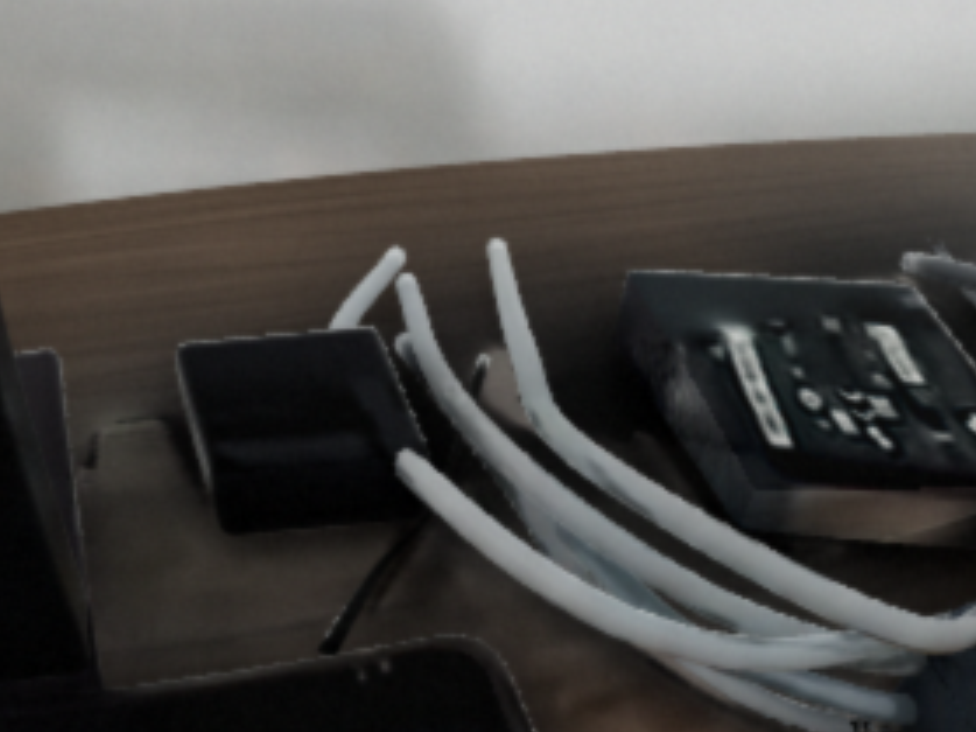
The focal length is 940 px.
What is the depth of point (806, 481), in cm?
18.7
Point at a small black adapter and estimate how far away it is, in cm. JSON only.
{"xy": [257, 439], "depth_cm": 19.3}
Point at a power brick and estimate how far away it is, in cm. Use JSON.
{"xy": [767, 429], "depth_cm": 19.9}
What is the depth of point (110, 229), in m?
0.30
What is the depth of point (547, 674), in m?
0.17
